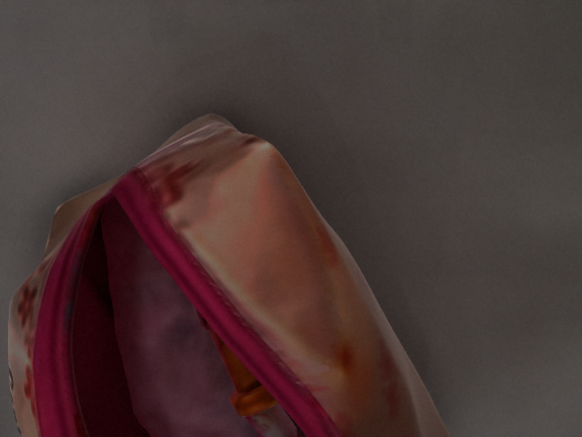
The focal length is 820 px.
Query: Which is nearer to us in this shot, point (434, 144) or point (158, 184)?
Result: point (158, 184)
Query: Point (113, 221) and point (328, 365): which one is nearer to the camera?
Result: point (328, 365)
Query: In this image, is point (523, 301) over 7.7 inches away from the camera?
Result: Yes
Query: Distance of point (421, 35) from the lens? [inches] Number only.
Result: 9
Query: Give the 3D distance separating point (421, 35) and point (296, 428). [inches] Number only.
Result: 4
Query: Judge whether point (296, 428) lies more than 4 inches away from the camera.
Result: Yes
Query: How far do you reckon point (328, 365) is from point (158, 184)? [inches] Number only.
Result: 2
